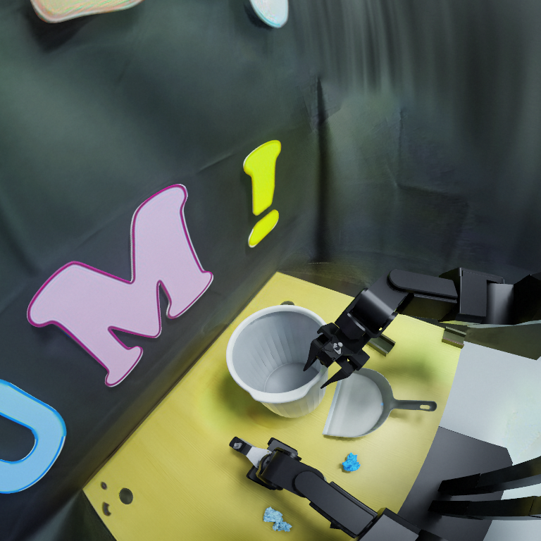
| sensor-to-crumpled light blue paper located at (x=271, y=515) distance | 442 millimetres |
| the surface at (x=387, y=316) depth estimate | 389 millimetres |
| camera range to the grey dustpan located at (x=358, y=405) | 640 millimetres |
